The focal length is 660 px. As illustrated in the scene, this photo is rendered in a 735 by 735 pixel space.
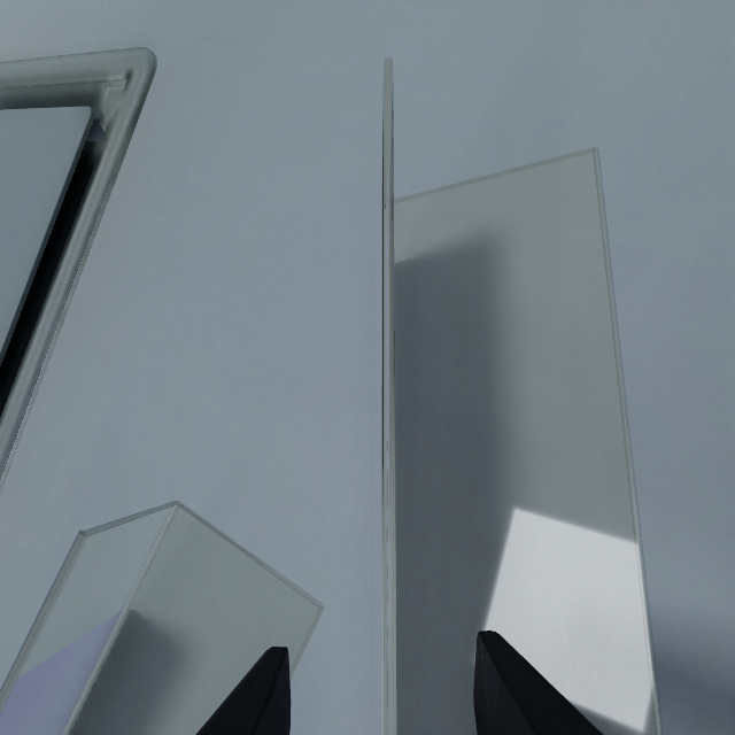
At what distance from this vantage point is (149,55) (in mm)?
240

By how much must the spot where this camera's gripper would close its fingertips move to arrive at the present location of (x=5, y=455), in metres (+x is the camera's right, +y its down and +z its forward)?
(-0.122, -0.019, 0.112)

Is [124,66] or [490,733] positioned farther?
[124,66]

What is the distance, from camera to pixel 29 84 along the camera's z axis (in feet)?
0.90

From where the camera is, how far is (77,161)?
24.5 centimetres

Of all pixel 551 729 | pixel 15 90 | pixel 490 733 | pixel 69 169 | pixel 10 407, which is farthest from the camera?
pixel 15 90

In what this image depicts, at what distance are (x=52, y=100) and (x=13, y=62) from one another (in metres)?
0.03

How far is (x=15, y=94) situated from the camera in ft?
0.93

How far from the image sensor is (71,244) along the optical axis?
0.23 metres

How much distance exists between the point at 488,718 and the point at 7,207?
0.828 ft

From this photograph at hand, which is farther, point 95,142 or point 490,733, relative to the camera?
point 95,142

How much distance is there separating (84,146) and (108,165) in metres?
0.03

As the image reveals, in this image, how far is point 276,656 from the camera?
0.10m

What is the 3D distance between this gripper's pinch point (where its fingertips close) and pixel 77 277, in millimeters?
178

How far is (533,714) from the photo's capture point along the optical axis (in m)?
0.07

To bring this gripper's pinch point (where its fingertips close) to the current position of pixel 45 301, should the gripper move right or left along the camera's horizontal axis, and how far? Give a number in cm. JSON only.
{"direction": "left", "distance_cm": 11.5}

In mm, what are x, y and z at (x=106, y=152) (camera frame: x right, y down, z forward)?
(-94, -77, 236)

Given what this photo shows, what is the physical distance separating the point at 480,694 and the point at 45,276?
214 millimetres

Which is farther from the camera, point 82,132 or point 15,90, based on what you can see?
point 15,90

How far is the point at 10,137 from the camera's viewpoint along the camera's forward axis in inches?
10.56

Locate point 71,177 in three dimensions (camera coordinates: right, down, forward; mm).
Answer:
(-110, -71, 245)

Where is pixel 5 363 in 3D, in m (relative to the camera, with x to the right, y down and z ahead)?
(-0.132, -0.001, 0.239)

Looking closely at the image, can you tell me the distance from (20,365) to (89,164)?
0.263 ft

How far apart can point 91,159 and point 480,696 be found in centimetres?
23.1

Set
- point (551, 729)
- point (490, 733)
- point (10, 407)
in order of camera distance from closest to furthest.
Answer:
point (551, 729)
point (490, 733)
point (10, 407)

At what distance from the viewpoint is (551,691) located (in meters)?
0.08

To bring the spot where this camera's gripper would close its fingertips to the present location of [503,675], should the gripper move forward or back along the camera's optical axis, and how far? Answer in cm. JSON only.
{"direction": "back", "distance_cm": 2.1}
